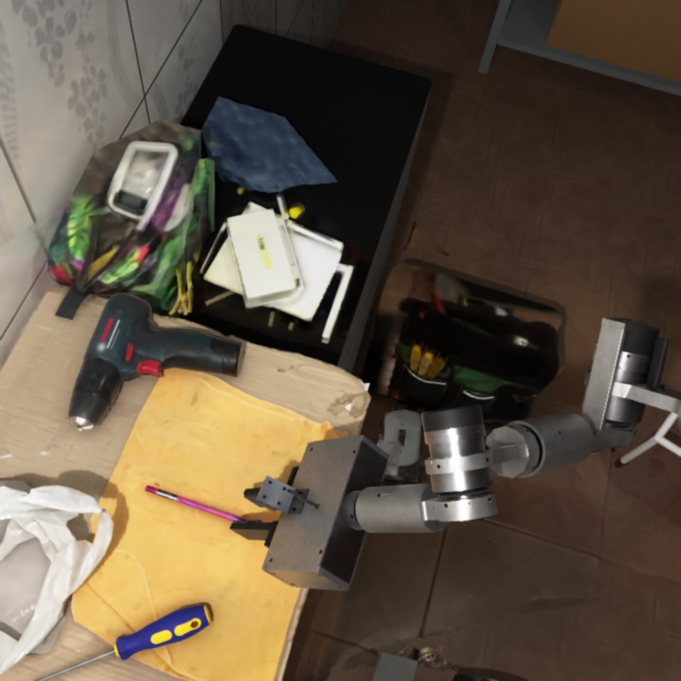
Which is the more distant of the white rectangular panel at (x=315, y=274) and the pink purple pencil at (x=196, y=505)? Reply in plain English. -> In this photo, of the white rectangular panel at (x=315, y=274) and the pink purple pencil at (x=196, y=505), the more distant one is the white rectangular panel.
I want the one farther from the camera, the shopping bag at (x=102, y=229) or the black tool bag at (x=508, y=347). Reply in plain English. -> Of the pair the shopping bag at (x=102, y=229) and the black tool bag at (x=508, y=347), the one farther out is the black tool bag.
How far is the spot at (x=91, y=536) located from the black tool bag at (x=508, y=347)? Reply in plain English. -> The segment joining the spot at (x=91, y=536) and the black tool bag at (x=508, y=347) has a length of 1.062 m.
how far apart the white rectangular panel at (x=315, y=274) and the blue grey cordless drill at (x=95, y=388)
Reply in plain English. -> The distance from the white rectangular panel at (x=315, y=274) to the blue grey cordless drill at (x=95, y=388) is 0.425 m.
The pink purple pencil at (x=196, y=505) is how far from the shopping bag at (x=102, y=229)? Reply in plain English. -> The real-world distance between the shopping bag at (x=102, y=229) and the pink purple pencil at (x=196, y=505) is approximately 0.407 m.
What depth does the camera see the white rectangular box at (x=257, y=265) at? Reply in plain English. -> From the lens, the white rectangular box at (x=257, y=265) is about 1.212 m away.
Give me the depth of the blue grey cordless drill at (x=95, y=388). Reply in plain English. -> The z-distance from the camera to the blue grey cordless drill at (x=95, y=388) is 0.937 m.
